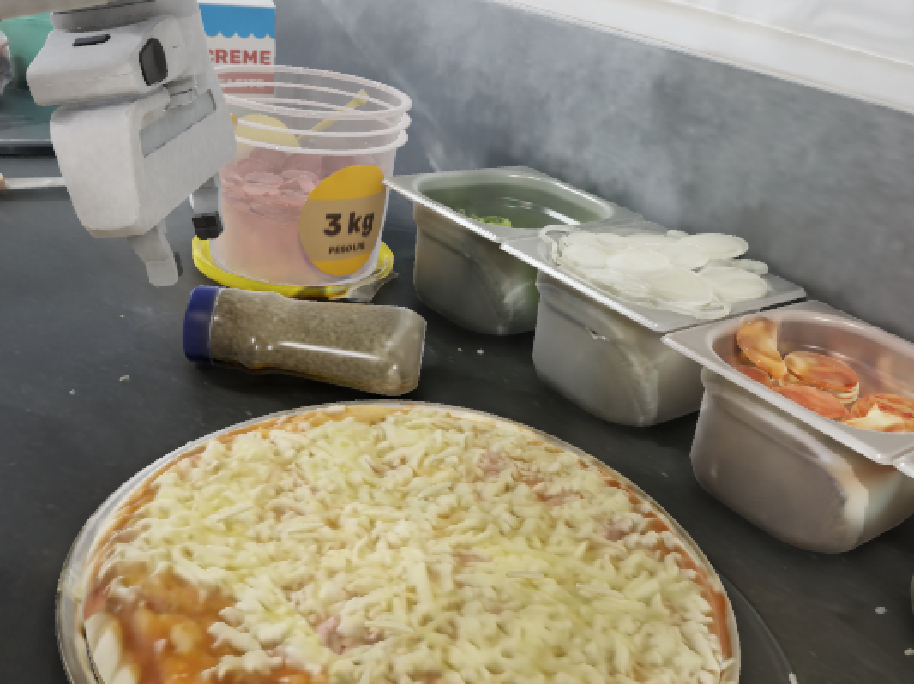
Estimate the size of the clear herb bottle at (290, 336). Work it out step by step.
Actual span ≈ 15.0 cm
Edge pixels: (210, 325), (421, 355)
Apparent span = √((421 - 210)² + (355 - 325)²) = 213 px
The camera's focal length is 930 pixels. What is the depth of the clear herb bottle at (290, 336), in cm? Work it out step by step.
Distance = focal length · actual span / apparent span = 930 · 15.0 / 213 = 65.5 cm
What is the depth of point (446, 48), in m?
1.00
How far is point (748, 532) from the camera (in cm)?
59.1
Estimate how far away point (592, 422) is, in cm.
69.1
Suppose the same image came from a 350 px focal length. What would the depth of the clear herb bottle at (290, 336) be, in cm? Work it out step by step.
Distance = focal length · actual span / apparent span = 350 · 15.0 / 213 = 24.6 cm
